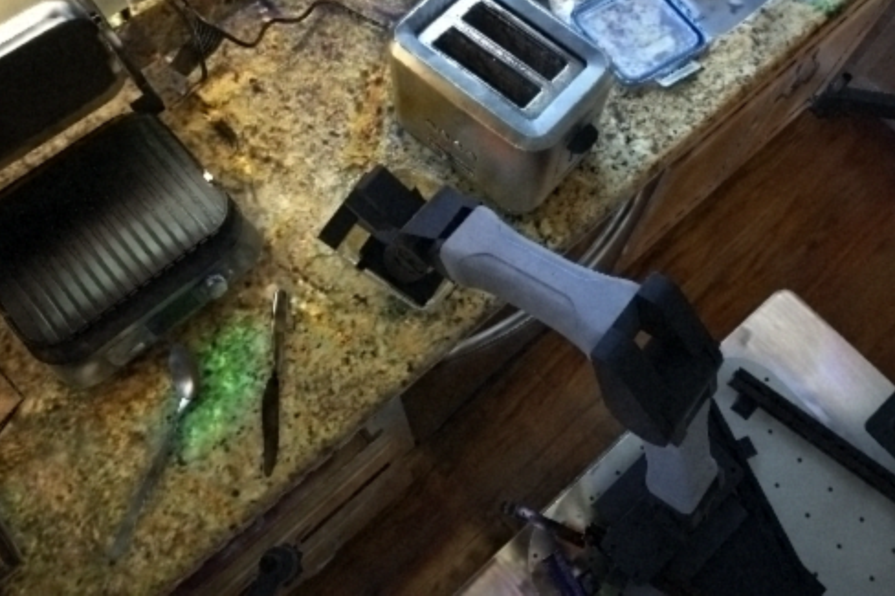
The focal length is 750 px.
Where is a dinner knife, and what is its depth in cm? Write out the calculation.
Location: (272, 400)
Opposite edges: (266, 478), (279, 288)
Span in the image = sqrt((279 - 266)^2 + (478 - 288)^2) = 190 px
Real span ≈ 23.7 cm
Depth = focal length * real span / span in the image = 750 * 23.7 / 190 = 93.6 cm
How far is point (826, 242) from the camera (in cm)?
205.1
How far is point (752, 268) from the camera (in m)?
2.013
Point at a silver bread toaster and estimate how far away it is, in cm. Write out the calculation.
Location: (472, 92)
Opposite edges: (406, 13), (586, 154)
Span in the image = sqrt((586 - 406)^2 + (154 - 13)^2) = 229 px
Real span ≈ 28.8 cm
Depth = focal length * real span / span in the image = 750 * 28.8 / 229 = 94.3 cm
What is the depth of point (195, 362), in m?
0.936
